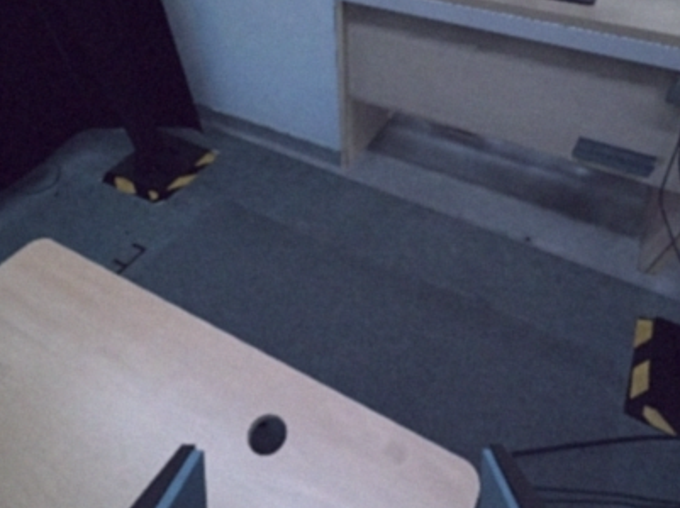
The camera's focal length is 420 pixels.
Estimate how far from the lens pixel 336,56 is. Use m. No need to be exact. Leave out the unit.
1.4

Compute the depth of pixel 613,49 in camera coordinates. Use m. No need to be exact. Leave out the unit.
1.0

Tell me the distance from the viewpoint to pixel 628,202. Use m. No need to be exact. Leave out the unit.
1.6

